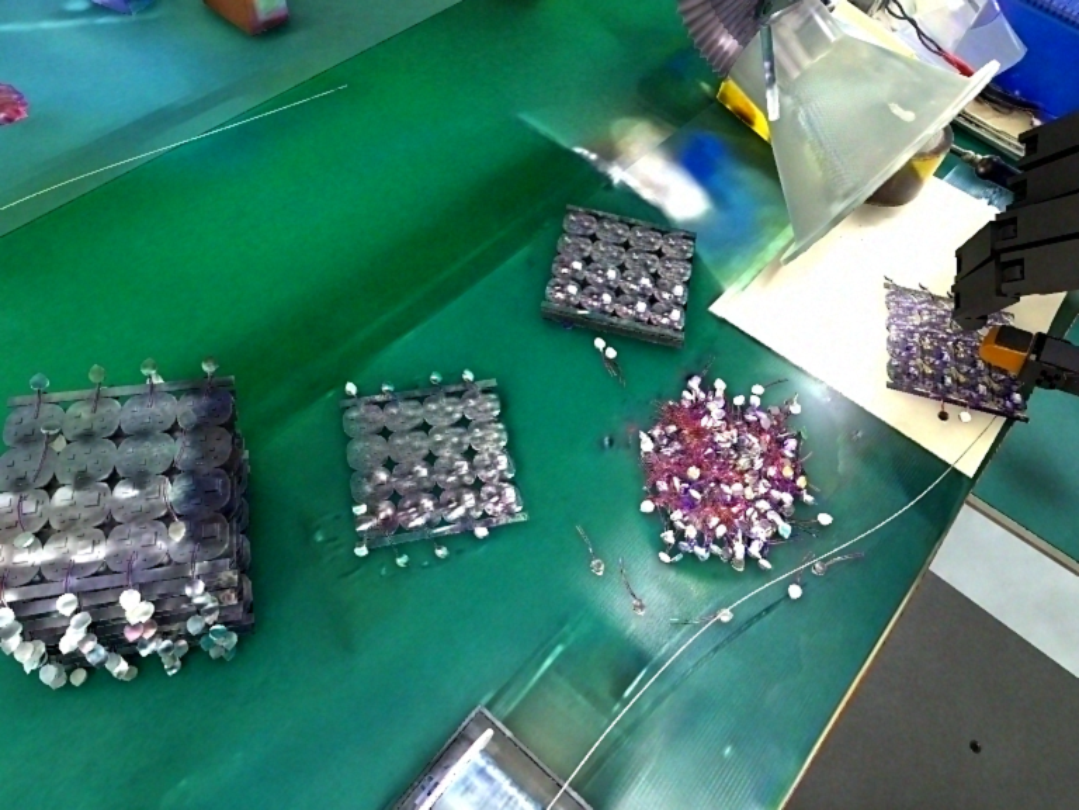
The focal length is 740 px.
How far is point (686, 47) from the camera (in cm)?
75.1
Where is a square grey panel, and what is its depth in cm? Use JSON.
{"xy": [370, 509], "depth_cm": 45.2}
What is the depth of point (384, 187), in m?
0.604
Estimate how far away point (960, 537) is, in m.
1.369
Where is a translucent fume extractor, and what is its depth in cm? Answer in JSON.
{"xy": [804, 69], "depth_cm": 48.8}
